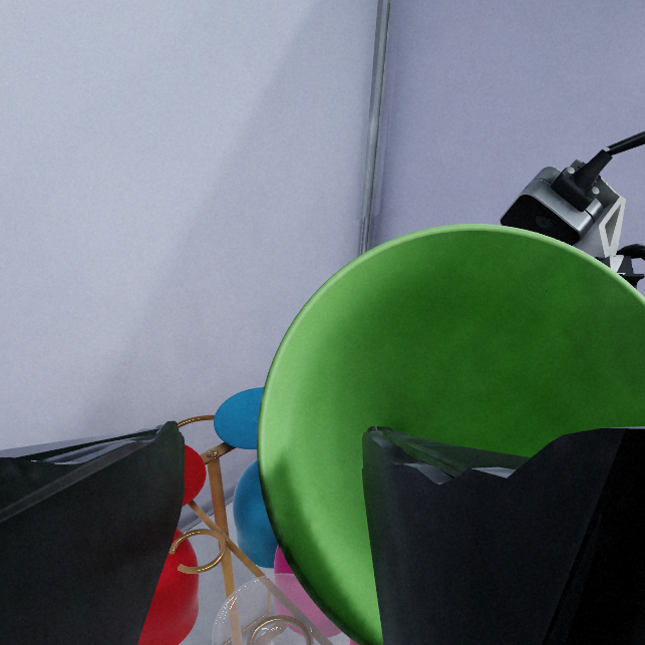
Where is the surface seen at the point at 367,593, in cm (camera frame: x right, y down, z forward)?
(1.0, 5.8, 9.9)

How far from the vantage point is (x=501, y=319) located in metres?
0.13

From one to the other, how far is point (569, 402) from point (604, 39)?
65.3 cm

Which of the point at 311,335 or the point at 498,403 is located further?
the point at 498,403

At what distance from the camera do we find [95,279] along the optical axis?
55.1 centimetres

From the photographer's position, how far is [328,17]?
27.33 inches

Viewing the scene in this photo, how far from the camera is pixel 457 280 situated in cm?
11.9

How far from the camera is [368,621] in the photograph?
8.6cm

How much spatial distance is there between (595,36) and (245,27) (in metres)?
0.43

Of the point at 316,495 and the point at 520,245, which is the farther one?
the point at 316,495

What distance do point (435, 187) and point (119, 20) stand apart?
0.50 m

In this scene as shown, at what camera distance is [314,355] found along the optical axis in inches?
5.03

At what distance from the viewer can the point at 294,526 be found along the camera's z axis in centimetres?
9.2

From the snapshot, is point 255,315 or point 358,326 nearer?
point 358,326

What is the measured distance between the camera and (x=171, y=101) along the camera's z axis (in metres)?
0.56

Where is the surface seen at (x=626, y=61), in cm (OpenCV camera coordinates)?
(36.3, -31.0, 58.7)

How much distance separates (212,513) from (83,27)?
68.2 centimetres
